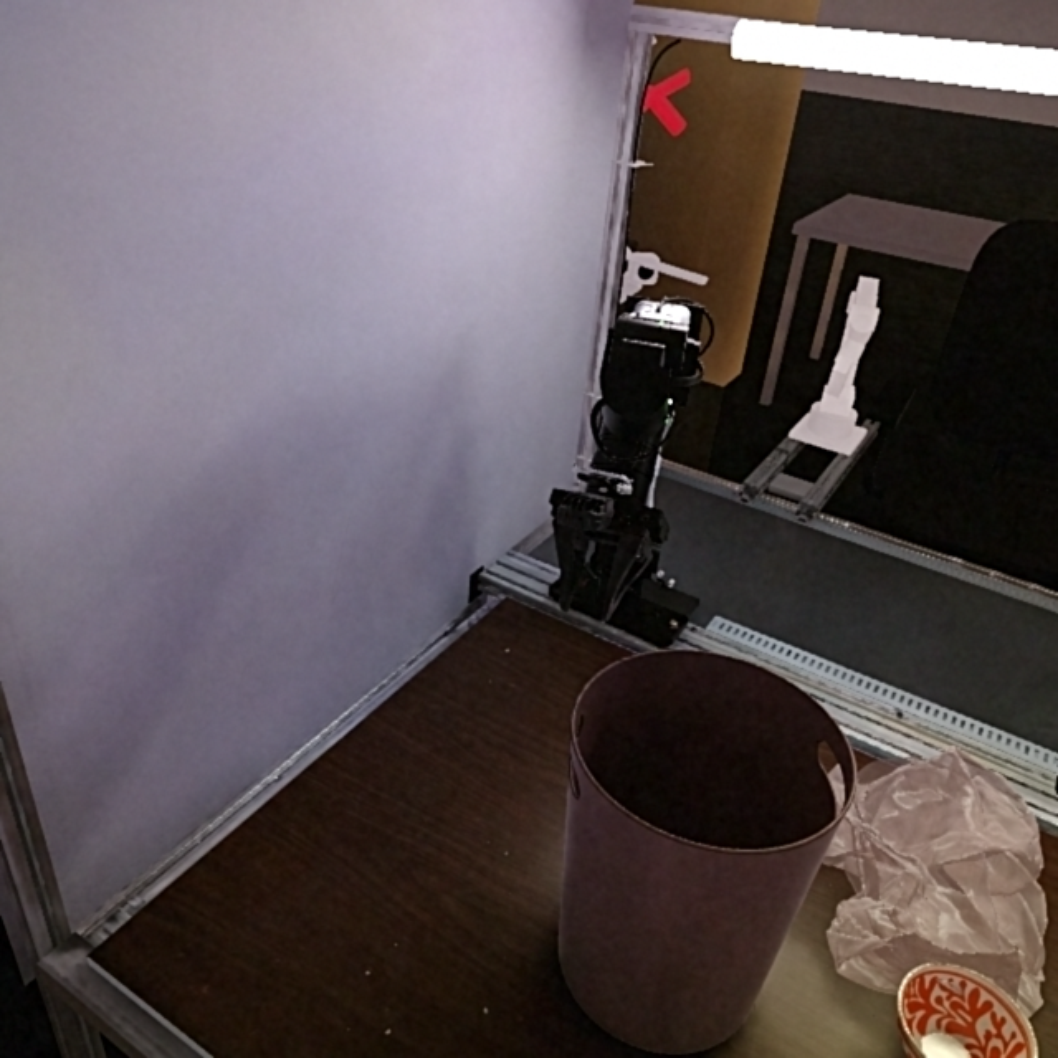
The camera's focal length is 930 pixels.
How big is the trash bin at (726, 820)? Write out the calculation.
Physical size ≈ 34.0 cm
Edge pixels: (586, 1013), (756, 664)
Size in the image = √((756 − 586)² + (1013 − 664)²) = 388 px
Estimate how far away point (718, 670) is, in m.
0.842
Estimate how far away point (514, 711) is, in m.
1.166
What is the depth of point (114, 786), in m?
0.907
